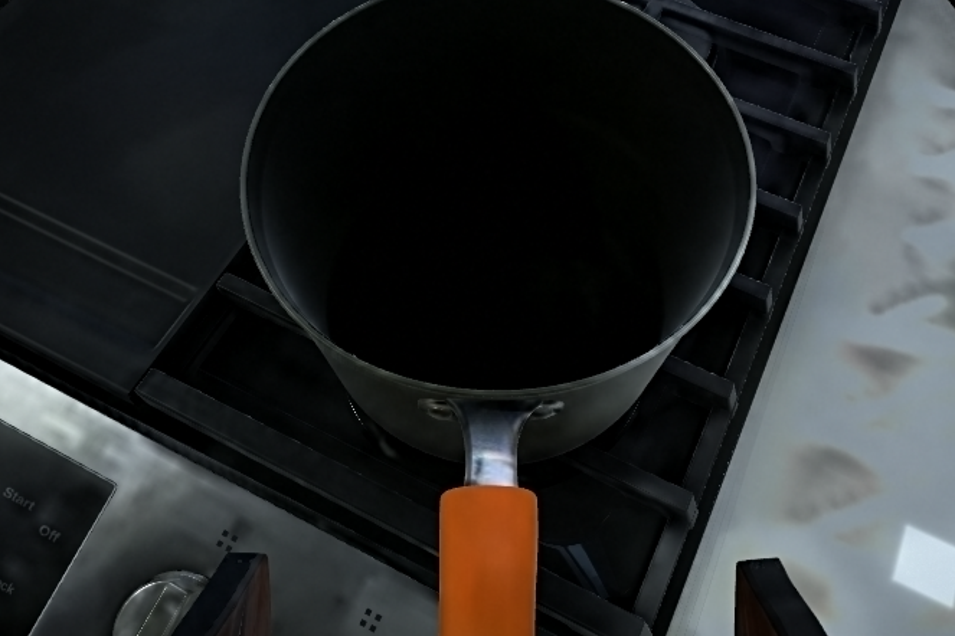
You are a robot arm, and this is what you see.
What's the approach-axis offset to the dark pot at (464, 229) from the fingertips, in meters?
0.291 meters
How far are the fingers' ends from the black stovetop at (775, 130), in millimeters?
392 millimeters
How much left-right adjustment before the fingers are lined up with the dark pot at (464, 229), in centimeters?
left: 2.7 centimeters
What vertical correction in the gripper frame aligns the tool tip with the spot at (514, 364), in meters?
down: 0.028 meters
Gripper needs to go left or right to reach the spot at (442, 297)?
left
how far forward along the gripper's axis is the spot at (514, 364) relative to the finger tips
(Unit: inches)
9.7 inches
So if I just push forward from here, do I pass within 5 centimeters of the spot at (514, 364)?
yes
